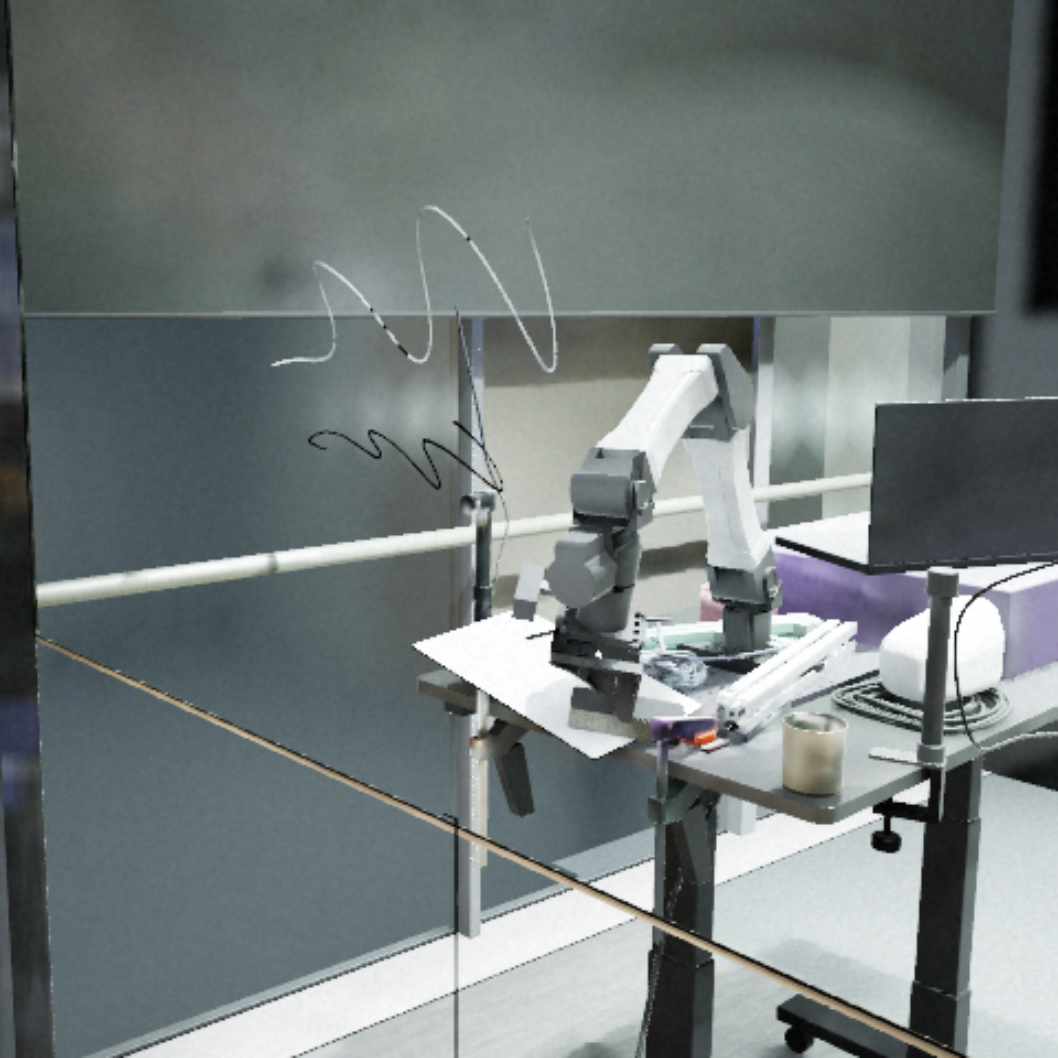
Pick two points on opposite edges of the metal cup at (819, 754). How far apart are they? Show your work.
Physical span ~ 5.9 cm
Opposite edges: (782, 754), (843, 754)
Apparent span = 843 - 782 = 61 px
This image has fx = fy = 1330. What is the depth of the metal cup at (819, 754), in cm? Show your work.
Depth = focal length * physical span / apparent span = 1330 * 5.9 / 61 = 128.6 cm
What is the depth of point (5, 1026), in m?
2.006
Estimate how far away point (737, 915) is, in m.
3.034
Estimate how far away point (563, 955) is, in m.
2.850
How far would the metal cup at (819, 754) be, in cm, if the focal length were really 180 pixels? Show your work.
Depth = focal length * physical span / apparent span = 180 * 5.9 / 61 = 17.4 cm
